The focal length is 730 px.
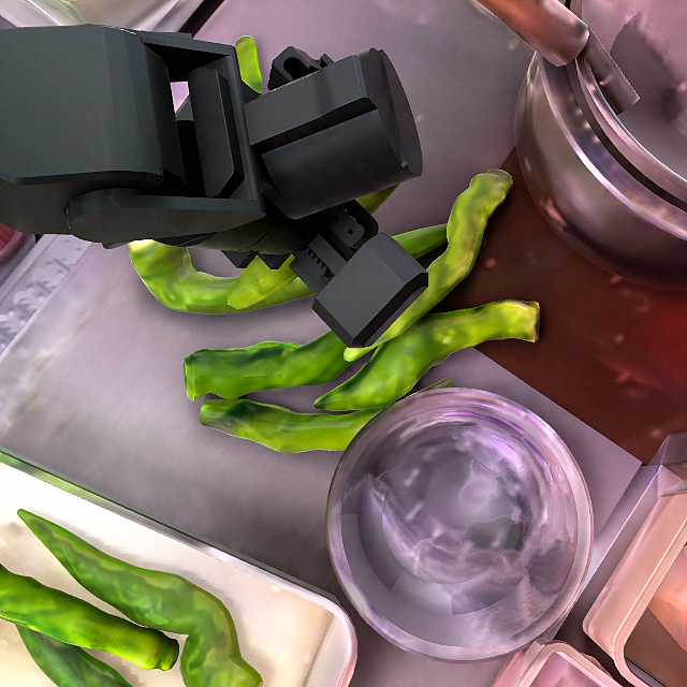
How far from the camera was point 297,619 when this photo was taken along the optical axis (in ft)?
1.87

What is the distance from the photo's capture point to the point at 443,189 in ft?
2.11

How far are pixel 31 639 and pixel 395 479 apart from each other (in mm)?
300

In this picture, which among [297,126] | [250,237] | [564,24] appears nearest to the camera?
[297,126]

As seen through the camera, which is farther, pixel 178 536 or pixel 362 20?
pixel 362 20

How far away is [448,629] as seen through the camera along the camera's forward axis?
1.732ft

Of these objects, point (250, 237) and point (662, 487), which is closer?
point (250, 237)

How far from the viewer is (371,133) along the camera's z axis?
0.29 meters

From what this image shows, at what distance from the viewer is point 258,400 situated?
60.7cm

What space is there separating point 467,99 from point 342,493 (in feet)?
1.22

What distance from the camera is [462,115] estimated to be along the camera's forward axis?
65.7 cm

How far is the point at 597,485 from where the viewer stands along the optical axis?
59.6 centimetres

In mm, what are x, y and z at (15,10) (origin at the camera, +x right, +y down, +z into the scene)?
(-305, -310, 681)

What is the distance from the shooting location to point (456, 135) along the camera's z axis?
65.3 centimetres

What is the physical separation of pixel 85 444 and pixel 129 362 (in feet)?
0.25

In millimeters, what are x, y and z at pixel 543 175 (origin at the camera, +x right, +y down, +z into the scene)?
(164, -138, 600)

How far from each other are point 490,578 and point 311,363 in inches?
8.58
